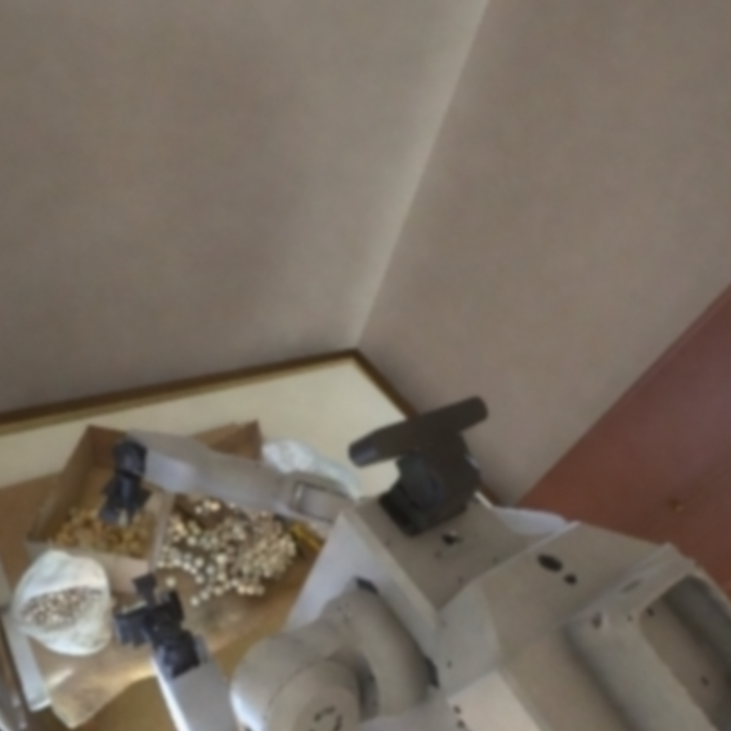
Of the brown fringed cloth at (241, 609) and the plastic bag at (98, 620), the camera is closer to the plastic bag.
Measured point to point, the spot at pixel (138, 660) and the brown fringed cloth at (241, 609) are 27.5 cm apart.
Straight-line distance, the spot at pixel (22, 332) to the plastic bag at (98, 620): 167.4 cm.
Looking through the camera, the spot at pixel (102, 294) is about 214.0 cm away.
From the viewpoint of this photo, the spot at pixel (138, 660) is 83.4 cm away.
The distance between the lens and the spot at pixel (9, 298) is 187.8 cm.
Of the spot at pixel (218, 641) and the spot at pixel (22, 332), the more distant from the viewpoint is the spot at pixel (22, 332).
From where the picture was taken, the spot at pixel (560, 632) is about 39.0 cm away.
